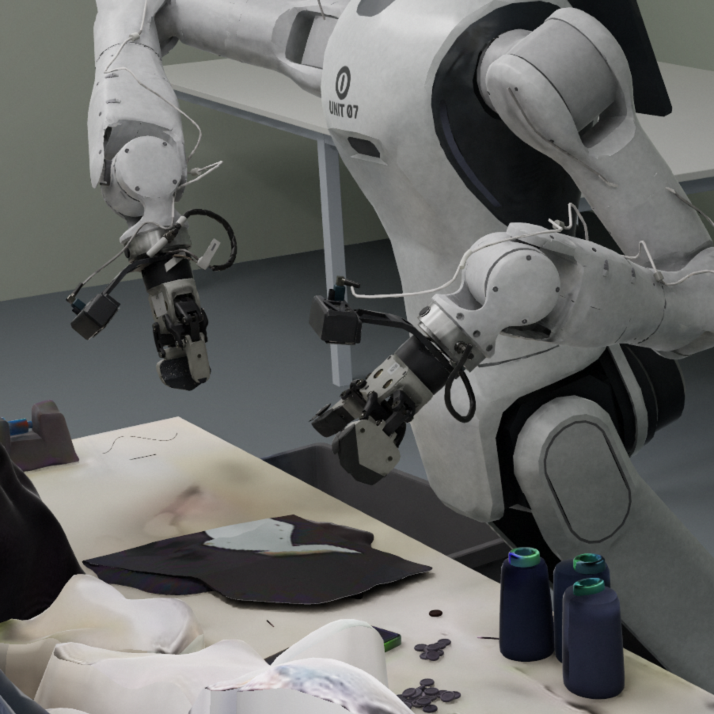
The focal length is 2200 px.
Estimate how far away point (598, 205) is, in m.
2.32
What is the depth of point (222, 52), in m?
2.73
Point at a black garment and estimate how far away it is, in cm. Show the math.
Pixel: (169, 567)
Opposite edges: (129, 549), (432, 567)
Span in pixels = √((432 - 129)² + (567 - 549)²) = 304 px
Real span ≈ 37.0 cm
Distance = focal length · real span / span in pixels = 2200 · 37.0 / 304 = 267.8 cm
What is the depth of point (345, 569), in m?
2.47
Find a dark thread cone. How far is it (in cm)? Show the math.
Pixel: (601, 656)
Opposite edges: (593, 577), (593, 698)
Span in pixels = 698 - 577 = 121 px
Real span ≈ 11.7 cm
Distance = focal length · real span / span in pixels = 2200 · 11.7 / 121 = 212.7 cm
